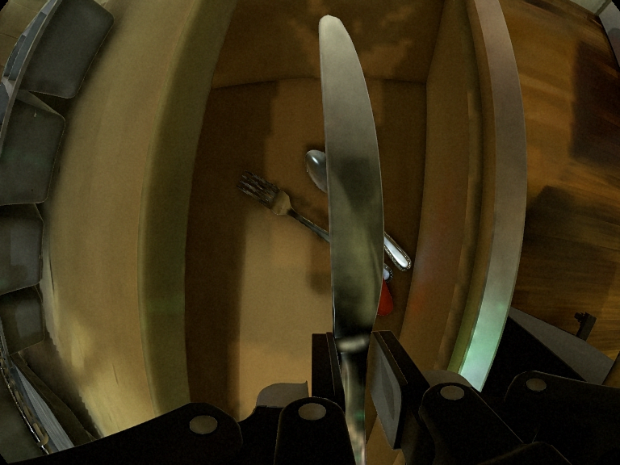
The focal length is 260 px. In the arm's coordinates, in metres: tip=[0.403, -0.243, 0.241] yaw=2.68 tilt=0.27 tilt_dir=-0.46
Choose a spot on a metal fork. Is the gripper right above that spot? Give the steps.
Metal fork: at (282, 200)
Where the gripper would land: (372, 270)
Offset right in the picture: about -0.100 m
Offset up in the picture: about 0.074 m
Picture right, in the arm's axes = (cos(yaw), sin(yaw)) = (cos(2.68), sin(2.68)) = (-0.895, 0.445)
Picture up, in the arm's axes = (-sin(yaw), cos(yaw)) = (-0.445, -0.895)
Move = offset right * picture right + offset up * picture up = -0.100 * (-0.895, 0.445) + 0.074 * (-0.445, -0.895) = (0.057, -0.111) m
New position = tip + move = (0.403, -0.243) + (0.057, -0.111) = (0.460, -0.354) m
Length of the move = sqrt(0.057^2 + (-0.111)^2) = 0.125 m
Lined up (within 0.02 m)? 0.125 >= 0.02, so no
